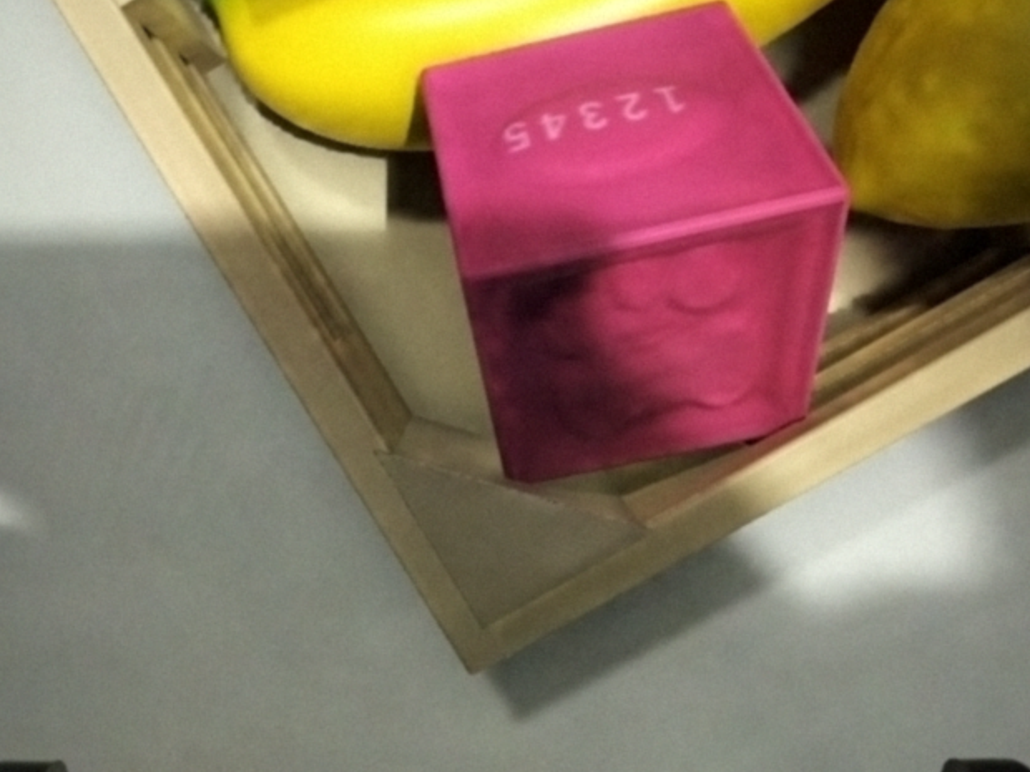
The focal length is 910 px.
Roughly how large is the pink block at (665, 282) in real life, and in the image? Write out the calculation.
Physical size ≈ 7.5 cm
Edges: (607, 25), (703, 448)
Size in the image = √((703 - 607)² + (448 - 25)²) = 434 px
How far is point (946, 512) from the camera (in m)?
0.206
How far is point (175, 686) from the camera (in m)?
0.216
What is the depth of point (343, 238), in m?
0.199
